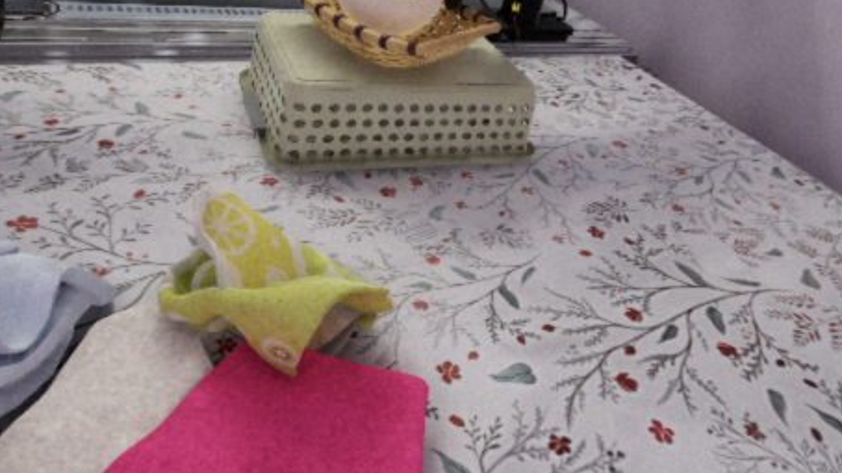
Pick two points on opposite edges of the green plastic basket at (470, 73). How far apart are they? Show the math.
True span ≈ 30.2 cm
Opposite edges: (243, 91), (535, 91)
Span in pixels = 535 - 243 = 292 px
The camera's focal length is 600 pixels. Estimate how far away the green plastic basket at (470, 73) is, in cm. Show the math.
Depth = focal length · true span / span in pixels = 600 · 30.2 / 292 = 62.1 cm
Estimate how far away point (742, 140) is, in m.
0.827
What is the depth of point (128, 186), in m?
0.484
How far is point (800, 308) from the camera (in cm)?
53.4
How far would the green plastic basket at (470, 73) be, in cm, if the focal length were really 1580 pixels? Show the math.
Depth = focal length · true span / span in pixels = 1580 · 30.2 / 292 = 163.4 cm
